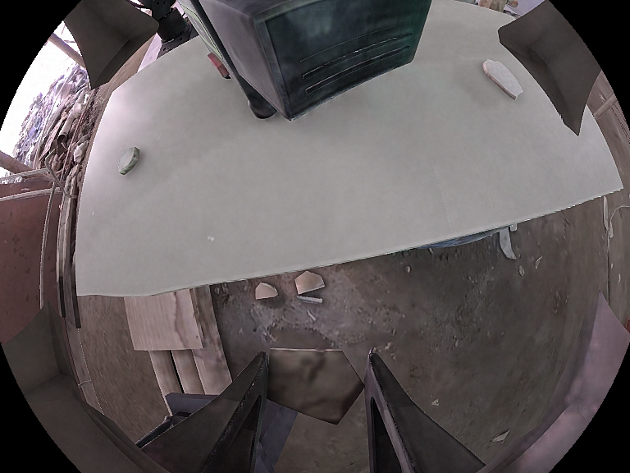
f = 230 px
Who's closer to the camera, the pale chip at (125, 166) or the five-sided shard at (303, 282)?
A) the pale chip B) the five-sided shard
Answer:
A) the pale chip
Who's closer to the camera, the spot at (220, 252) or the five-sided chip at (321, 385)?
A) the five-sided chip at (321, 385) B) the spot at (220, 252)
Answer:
A) the five-sided chip at (321, 385)
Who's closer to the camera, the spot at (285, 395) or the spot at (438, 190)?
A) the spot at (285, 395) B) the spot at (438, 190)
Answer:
A) the spot at (285, 395)
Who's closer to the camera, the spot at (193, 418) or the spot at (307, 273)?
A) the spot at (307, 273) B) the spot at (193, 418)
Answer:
B) the spot at (193, 418)
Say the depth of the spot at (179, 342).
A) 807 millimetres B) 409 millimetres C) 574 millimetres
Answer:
B) 409 millimetres
